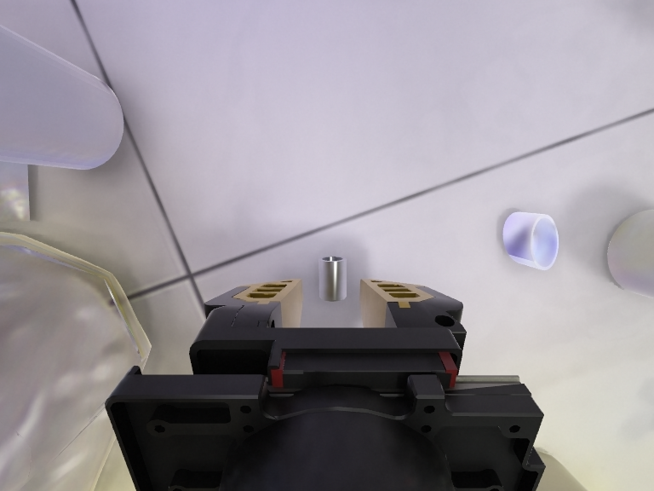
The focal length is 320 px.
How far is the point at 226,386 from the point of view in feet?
0.231

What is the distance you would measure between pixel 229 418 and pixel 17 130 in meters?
0.135

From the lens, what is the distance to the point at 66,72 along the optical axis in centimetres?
14.0

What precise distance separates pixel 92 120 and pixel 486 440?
0.202 m

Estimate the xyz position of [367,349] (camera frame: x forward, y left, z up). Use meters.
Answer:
(0.080, -0.010, -0.026)

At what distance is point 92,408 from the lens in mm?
137

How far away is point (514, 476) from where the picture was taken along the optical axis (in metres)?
0.084

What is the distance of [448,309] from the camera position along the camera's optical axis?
10.3 cm

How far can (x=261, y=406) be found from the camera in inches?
2.73

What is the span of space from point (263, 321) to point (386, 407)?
1.53 inches

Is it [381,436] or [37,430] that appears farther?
[37,430]

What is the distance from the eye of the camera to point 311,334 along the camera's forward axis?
0.084 m

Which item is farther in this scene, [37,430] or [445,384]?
[37,430]

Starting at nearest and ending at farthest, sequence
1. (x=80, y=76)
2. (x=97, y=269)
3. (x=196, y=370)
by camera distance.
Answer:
(x=196, y=370), (x=80, y=76), (x=97, y=269)

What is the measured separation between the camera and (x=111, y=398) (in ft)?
0.224

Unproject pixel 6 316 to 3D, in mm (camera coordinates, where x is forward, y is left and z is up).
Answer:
(110, 111, -25)

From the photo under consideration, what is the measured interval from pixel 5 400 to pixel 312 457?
11.0 cm
